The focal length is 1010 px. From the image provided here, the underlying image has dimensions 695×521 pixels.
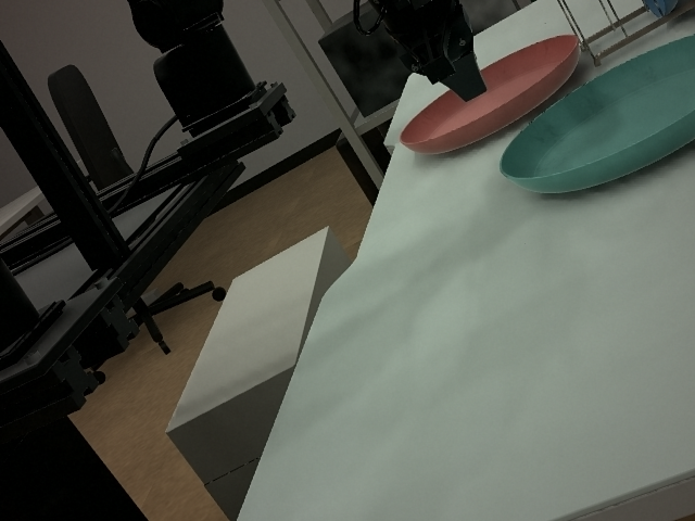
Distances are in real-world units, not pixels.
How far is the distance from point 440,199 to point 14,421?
41.1cm

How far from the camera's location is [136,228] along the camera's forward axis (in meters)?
1.041

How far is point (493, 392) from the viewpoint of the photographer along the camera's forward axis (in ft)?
1.700

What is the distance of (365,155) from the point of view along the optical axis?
280.5cm

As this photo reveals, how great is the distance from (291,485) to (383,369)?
102mm

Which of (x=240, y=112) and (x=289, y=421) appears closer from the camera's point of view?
(x=289, y=421)

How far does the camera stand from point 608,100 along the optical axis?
813 millimetres

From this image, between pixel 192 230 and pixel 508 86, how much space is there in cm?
36.4

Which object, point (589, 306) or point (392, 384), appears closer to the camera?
point (589, 306)

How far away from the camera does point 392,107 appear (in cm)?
275.4

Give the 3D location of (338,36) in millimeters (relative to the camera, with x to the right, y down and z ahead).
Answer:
(-25, -609, 2754)

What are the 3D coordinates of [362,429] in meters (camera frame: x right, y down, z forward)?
(0.008, 0.094, 0.565)

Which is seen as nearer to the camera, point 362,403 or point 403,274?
point 362,403

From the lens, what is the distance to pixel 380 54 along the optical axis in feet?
9.048

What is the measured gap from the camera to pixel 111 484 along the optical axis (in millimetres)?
1134

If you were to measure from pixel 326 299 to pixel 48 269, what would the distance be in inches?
16.85

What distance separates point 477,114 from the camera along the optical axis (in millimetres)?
1031
